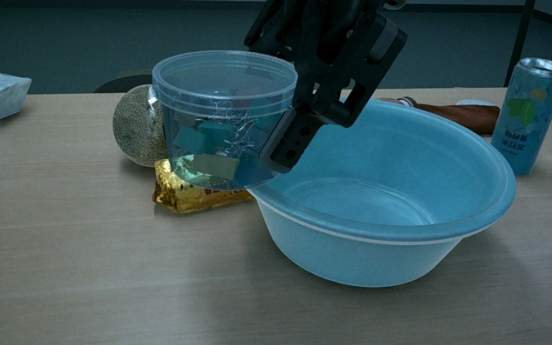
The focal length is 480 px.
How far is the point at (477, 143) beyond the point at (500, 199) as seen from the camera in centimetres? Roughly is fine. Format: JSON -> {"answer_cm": 8}
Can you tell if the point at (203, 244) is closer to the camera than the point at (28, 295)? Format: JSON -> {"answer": false}
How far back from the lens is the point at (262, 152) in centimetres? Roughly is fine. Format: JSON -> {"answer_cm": 28}
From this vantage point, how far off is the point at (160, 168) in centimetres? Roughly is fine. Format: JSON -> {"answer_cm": 45}
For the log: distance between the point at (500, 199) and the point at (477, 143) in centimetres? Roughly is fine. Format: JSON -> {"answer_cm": 9}
